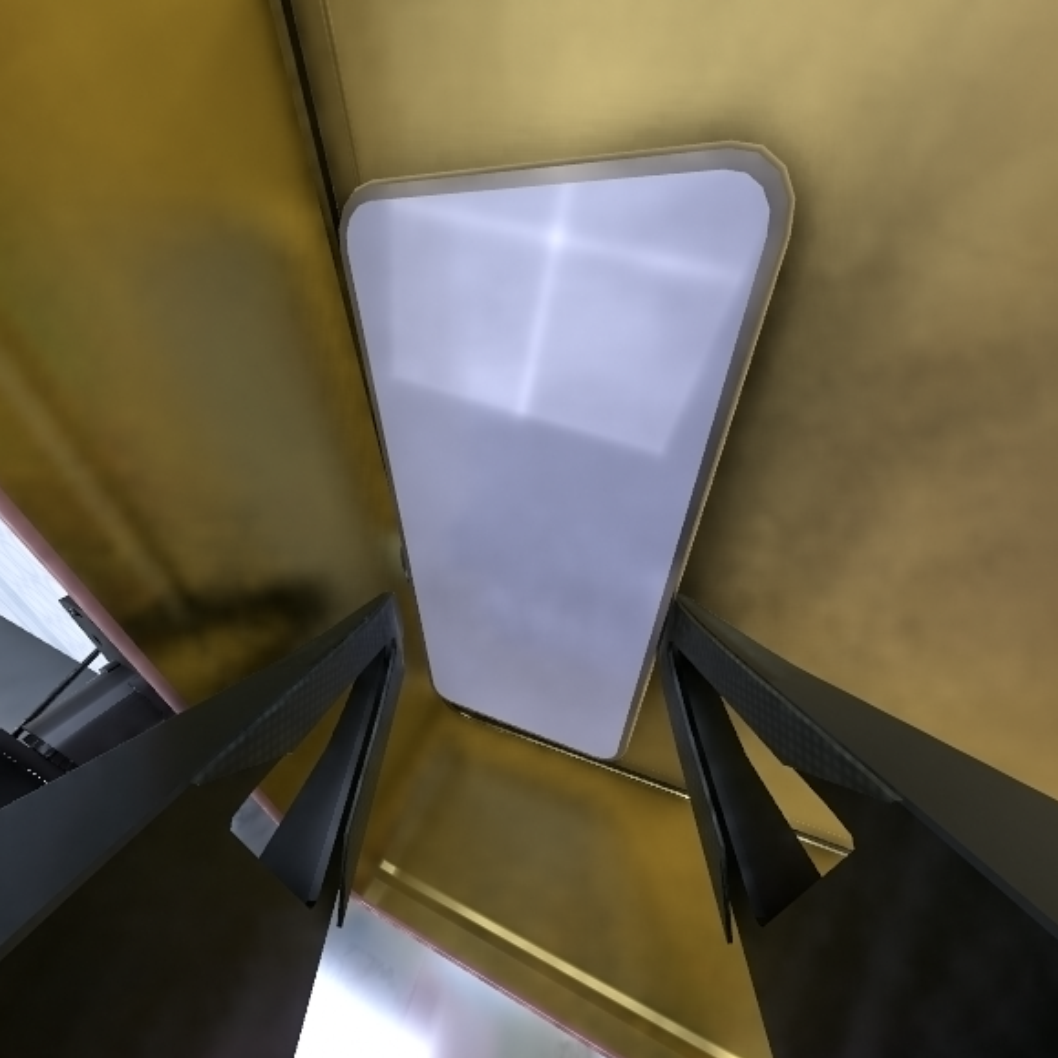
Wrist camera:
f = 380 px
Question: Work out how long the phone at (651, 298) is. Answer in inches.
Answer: That's around 5.4 inches.

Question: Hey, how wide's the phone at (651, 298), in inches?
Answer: Somewhere near 3.0 inches.

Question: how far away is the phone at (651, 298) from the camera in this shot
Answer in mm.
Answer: I'd say 59 millimetres.

